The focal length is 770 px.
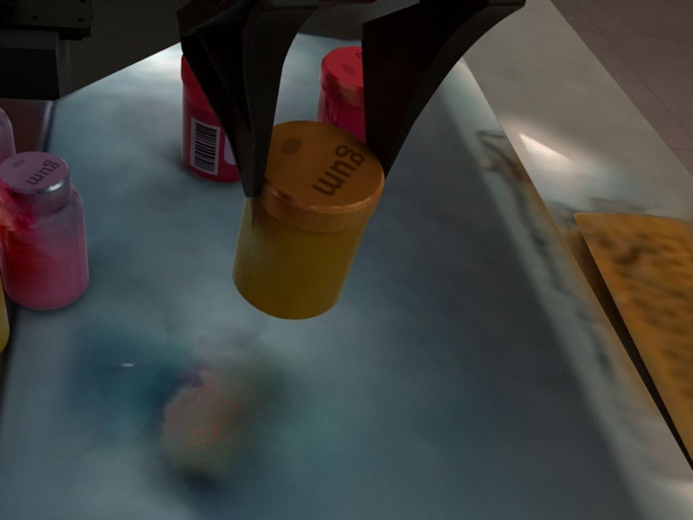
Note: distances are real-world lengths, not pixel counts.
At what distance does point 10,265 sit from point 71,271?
32mm

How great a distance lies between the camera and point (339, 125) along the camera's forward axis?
0.563 meters

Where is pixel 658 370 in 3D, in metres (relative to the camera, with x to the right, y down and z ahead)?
(0.235, 0.083, 0.584)

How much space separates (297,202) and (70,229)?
0.500 ft

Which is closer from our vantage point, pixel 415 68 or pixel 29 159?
pixel 415 68

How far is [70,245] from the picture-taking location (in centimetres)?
43.2

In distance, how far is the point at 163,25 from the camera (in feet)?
6.460

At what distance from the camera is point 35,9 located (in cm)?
71.7

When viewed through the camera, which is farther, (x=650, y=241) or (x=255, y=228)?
(x=650, y=241)

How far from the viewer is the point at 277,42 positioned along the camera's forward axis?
287 mm

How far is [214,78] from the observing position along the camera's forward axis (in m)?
0.349

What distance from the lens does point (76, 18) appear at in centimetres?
71.7

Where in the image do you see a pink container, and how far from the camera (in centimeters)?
(36,260), 42.6 centimeters

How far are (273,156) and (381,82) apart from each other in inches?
2.50

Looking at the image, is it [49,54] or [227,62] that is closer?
[227,62]

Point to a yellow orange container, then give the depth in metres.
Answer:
(260, 269), 0.385 metres

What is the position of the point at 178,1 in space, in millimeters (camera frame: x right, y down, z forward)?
(-420, -644, 1934)

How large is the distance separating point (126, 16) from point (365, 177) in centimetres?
176.1

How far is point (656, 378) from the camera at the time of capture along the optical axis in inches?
22.76
